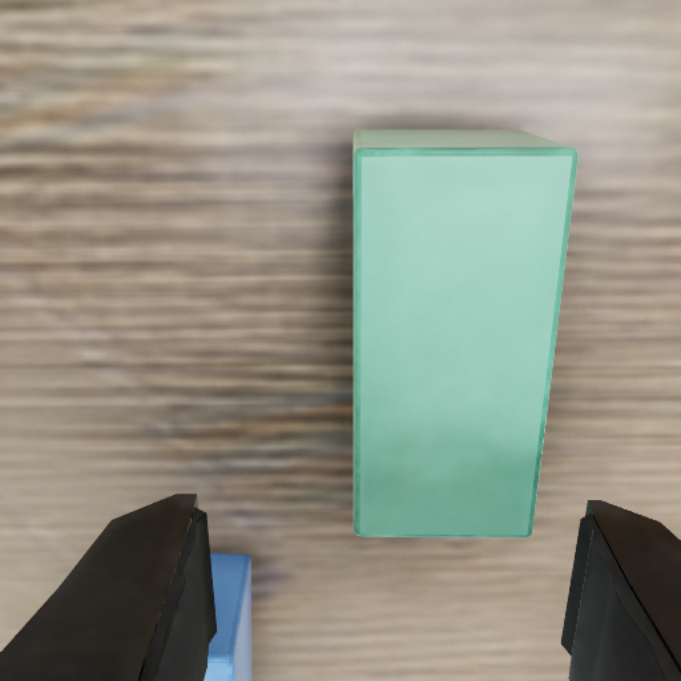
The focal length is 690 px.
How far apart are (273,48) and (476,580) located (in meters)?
0.113

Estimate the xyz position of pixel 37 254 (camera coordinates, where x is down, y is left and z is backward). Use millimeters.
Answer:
(-15, 54, -124)

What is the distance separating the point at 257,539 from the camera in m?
0.146

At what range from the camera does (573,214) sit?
121 mm

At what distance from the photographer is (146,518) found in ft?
0.295

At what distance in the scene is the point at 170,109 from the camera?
115 mm

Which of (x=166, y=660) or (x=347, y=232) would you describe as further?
(x=347, y=232)

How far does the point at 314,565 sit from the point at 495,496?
0.056m

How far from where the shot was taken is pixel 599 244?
0.123 m

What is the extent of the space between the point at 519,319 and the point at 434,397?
1.7 cm

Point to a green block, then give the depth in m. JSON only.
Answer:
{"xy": [482, 256], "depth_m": 0.093}

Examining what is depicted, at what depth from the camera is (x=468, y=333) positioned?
97mm

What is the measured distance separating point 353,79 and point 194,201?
34 mm

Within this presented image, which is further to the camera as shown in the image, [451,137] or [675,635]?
[451,137]

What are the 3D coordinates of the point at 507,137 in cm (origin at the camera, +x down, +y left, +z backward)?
(-3.0, -2.4, -10.1)

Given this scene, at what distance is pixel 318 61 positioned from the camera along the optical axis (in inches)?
4.42

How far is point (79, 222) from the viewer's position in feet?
0.400

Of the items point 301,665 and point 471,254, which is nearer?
point 471,254
